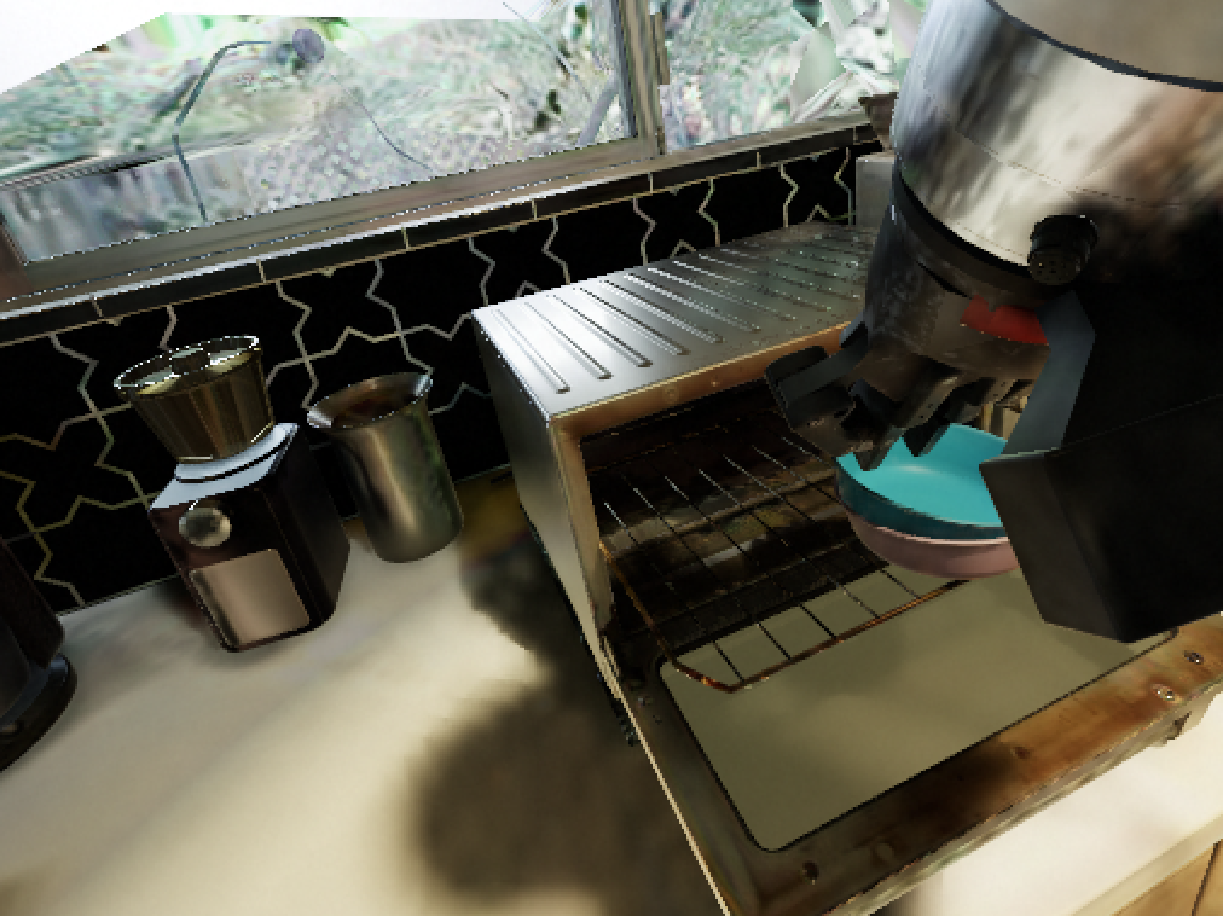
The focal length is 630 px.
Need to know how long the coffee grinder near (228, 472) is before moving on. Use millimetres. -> 290 mm
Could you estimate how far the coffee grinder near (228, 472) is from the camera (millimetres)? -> 582 mm
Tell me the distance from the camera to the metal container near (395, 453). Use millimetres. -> 646 mm
